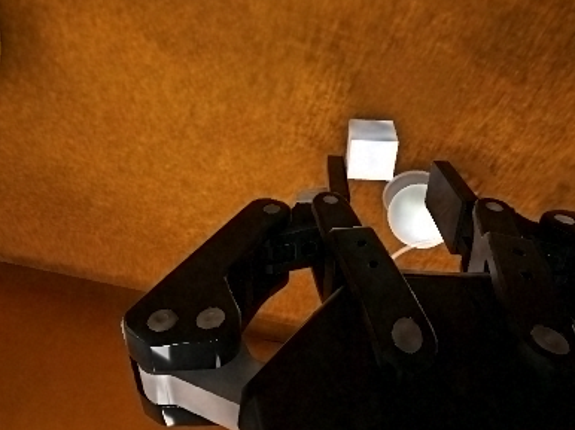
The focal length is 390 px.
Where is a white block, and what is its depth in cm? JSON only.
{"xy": [373, 152], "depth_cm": 20.1}
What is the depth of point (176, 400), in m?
0.079
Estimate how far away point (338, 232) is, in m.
0.097
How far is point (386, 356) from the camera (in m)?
0.066
